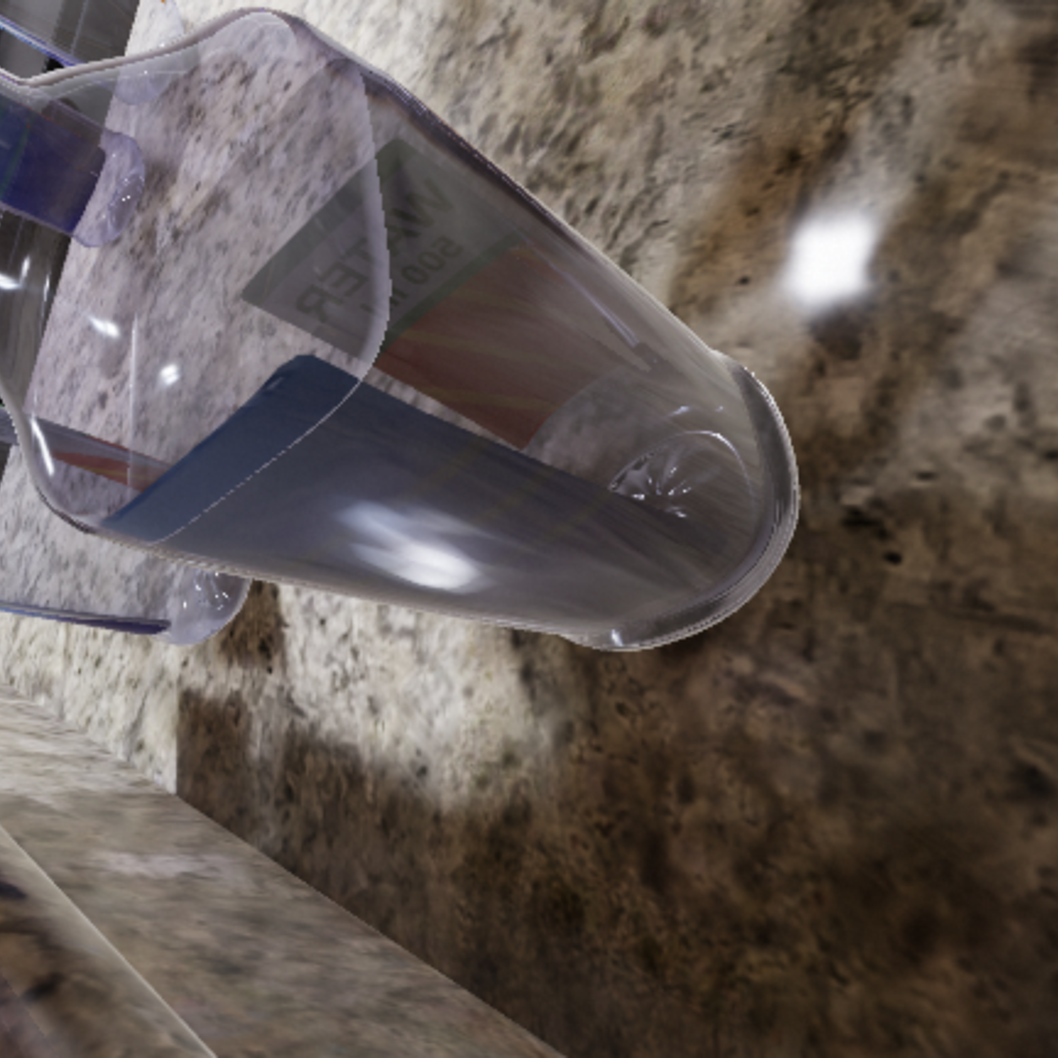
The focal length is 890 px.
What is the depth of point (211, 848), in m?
0.273
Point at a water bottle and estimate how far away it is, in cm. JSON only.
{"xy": [468, 361], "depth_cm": 10.6}
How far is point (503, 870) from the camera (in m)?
0.214
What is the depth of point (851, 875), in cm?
15.9
